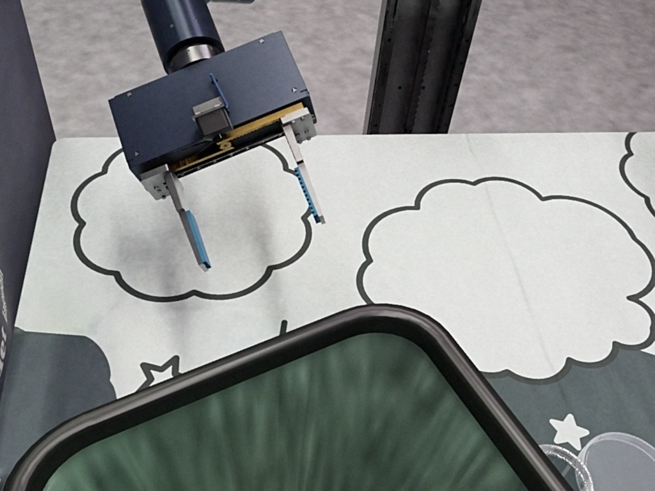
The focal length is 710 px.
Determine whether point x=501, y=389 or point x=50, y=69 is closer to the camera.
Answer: Point x=501, y=389
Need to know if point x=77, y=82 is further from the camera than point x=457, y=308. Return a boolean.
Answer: True
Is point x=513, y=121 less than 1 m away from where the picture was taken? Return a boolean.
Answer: False
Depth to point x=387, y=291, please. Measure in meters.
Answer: 0.76 m
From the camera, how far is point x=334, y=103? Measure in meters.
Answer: 2.21 m
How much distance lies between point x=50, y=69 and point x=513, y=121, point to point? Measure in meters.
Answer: 1.46 m
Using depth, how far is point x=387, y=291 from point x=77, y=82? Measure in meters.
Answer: 1.74 m
